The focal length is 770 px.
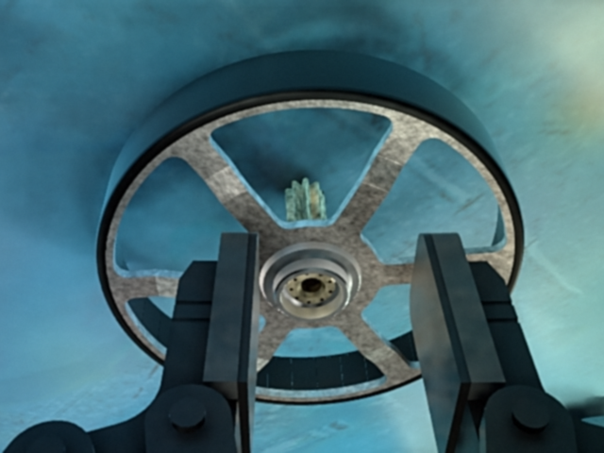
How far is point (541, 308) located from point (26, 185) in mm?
184

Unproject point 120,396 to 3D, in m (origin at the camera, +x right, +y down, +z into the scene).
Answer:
(-0.057, 0.053, 0.241)

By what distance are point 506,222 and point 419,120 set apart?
3.1cm

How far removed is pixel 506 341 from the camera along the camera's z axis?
4.96 inches

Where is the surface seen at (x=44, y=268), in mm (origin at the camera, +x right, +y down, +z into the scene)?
(-60, 10, 179)

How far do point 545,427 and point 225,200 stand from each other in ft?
0.22

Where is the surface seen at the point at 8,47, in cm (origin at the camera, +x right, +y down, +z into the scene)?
(-4.9, -3.0, 12.9)

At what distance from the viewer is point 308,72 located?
135mm

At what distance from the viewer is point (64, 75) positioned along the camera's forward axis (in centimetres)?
13.7

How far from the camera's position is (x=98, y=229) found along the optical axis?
149 millimetres

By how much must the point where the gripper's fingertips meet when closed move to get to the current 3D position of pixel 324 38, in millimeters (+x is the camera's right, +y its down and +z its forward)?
(-3, -48, 2)

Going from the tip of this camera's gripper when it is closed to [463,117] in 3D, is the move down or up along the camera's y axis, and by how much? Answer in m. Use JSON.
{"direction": "up", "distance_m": 0.032}

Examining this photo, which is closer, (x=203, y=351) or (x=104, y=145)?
(x=203, y=351)

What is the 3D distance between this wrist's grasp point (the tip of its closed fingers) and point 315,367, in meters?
0.05

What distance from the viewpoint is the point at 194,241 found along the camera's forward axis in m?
0.19

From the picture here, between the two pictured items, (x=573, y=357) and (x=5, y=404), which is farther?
(x=573, y=357)

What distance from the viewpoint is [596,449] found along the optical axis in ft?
0.36

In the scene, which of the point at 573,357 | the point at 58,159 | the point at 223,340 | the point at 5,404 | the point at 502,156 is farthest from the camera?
the point at 573,357

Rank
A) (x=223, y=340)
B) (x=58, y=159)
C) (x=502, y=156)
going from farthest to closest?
(x=502, y=156) → (x=58, y=159) → (x=223, y=340)

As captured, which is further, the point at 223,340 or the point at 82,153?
the point at 82,153

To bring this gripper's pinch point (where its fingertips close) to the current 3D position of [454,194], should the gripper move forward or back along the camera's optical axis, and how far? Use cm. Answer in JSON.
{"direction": "forward", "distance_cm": 5.6}

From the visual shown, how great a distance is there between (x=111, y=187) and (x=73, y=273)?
47mm

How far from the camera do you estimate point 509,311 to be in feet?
0.43

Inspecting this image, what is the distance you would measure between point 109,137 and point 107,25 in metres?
0.03

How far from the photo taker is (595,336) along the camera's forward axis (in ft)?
1.00

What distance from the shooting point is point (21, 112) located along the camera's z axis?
141 mm
